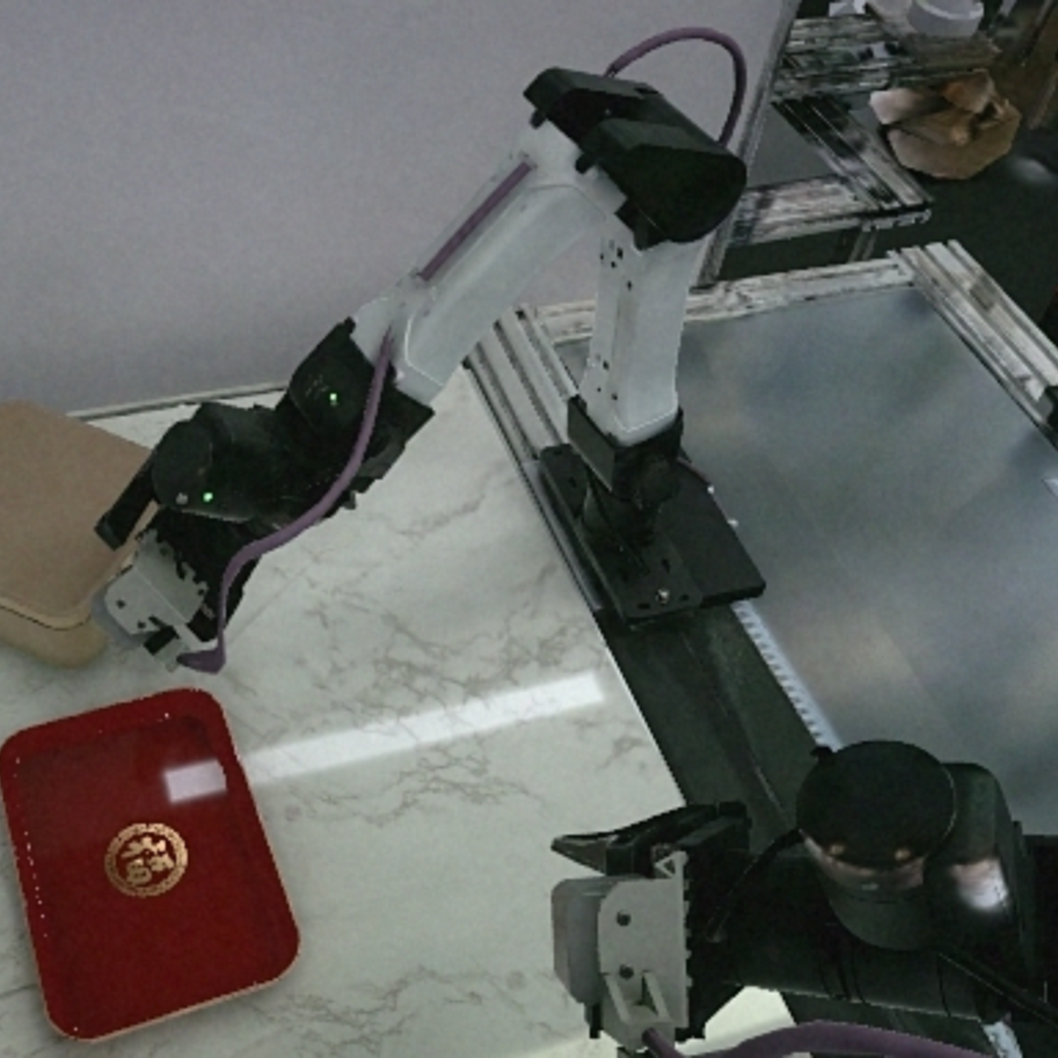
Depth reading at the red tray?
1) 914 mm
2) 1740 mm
1
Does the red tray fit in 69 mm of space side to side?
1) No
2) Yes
1
